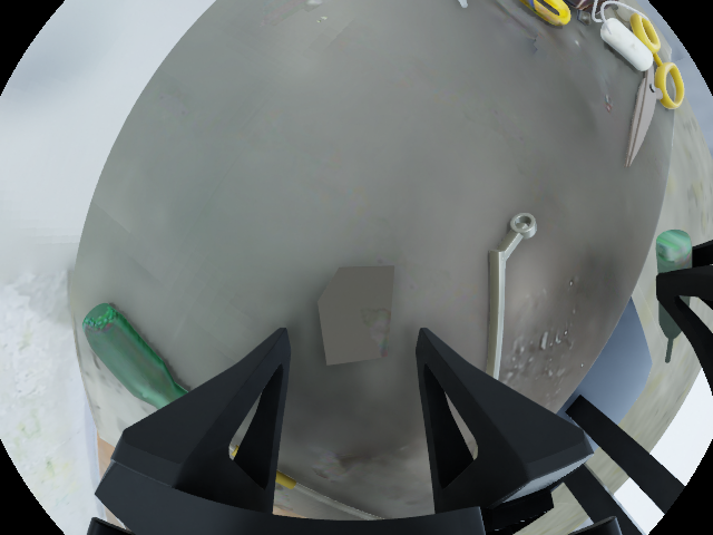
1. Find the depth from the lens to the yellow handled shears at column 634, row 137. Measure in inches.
About 4.5 inches.
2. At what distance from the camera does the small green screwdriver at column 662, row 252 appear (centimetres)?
6.7 centimetres.
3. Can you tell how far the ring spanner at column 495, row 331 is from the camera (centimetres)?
It's roughly 12.6 centimetres from the lens.
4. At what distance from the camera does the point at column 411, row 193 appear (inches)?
Estimated at 4.9 inches.
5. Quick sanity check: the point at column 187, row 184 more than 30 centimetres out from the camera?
No
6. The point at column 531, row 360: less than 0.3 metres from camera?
Yes
